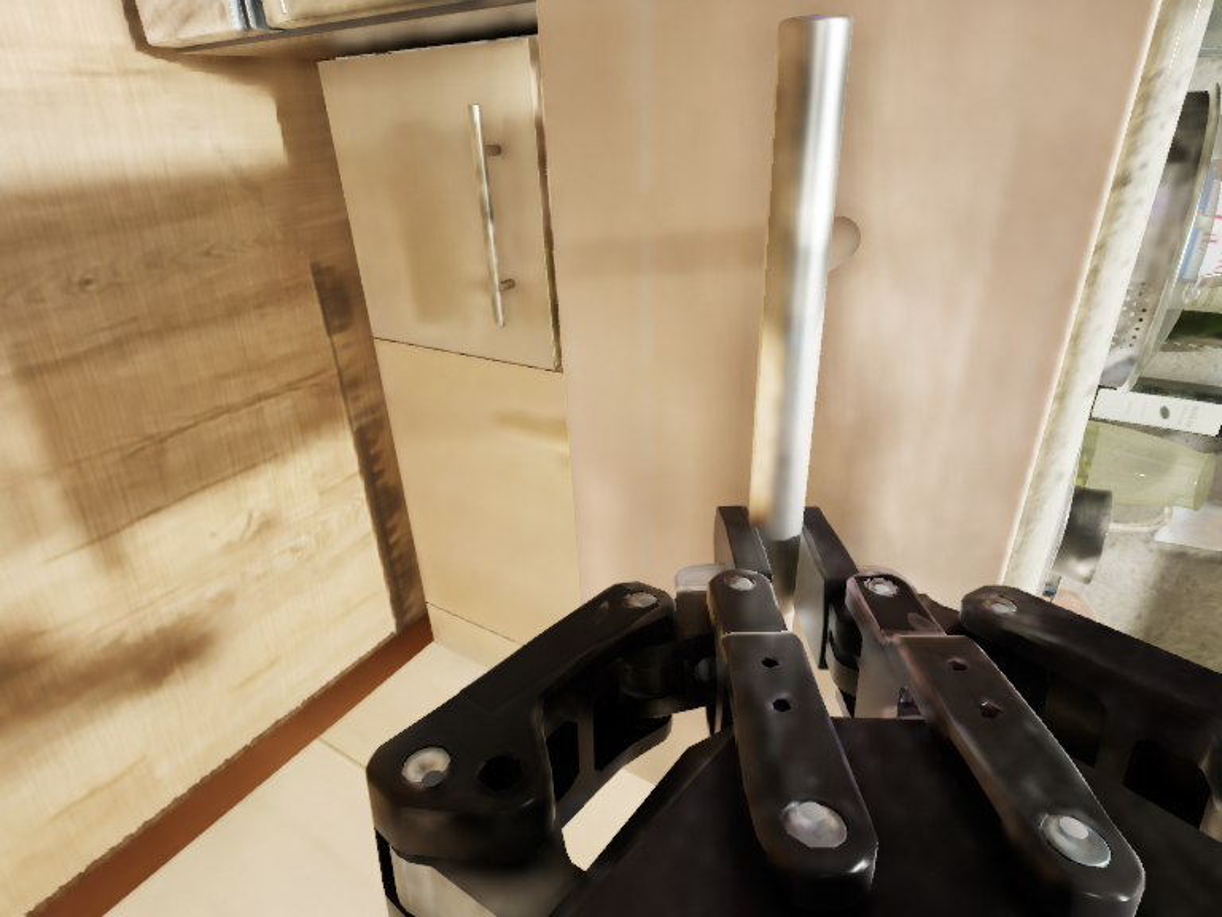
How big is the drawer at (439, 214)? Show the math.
Actual size ≈ 29.5 cm
Endpoints: (426, 49), (450, 351)
Size in pixels = √((450 - 426)² + (351 - 49)²) = 303 px
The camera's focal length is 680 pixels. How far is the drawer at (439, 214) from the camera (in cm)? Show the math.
Distance from the camera = focal length × actual size / size in pixels = 680 × 29.5 / 303 = 66.2 cm
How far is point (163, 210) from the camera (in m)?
0.74
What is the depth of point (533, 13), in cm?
52.7
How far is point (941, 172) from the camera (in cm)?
13.5
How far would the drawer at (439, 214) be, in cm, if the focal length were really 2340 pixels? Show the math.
Distance from the camera = focal length × actual size / size in pixels = 2340 × 29.5 / 303 = 227.8 cm
